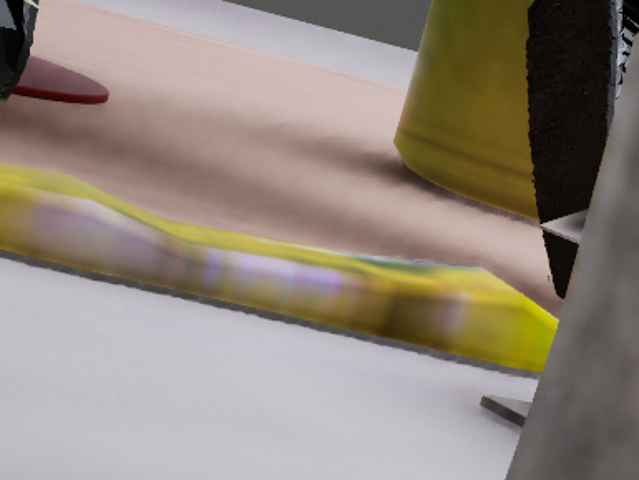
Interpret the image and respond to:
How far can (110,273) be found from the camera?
0.356 m

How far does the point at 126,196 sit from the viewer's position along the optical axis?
1.350 feet

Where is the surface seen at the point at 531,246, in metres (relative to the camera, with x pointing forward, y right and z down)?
(0.502, 0.041, 0.001)

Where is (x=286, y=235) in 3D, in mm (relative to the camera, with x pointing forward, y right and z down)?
(419, -5, -1)

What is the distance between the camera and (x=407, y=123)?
570 millimetres

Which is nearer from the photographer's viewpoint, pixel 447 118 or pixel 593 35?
pixel 593 35

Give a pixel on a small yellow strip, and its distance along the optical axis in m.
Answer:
(34, 210), 0.352 m

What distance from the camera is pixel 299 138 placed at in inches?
23.13

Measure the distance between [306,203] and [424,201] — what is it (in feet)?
0.208

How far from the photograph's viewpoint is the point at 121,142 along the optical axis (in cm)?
48.4

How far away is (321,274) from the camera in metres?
0.365

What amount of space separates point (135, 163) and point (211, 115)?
128mm

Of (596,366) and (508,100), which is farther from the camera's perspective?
(508,100)

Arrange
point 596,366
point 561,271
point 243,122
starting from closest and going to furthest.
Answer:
point 596,366 < point 561,271 < point 243,122

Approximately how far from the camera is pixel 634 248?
0.661 feet

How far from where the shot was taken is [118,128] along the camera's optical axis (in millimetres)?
505

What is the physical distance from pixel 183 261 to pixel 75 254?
1.5 cm

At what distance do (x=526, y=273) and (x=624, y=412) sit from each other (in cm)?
26.0
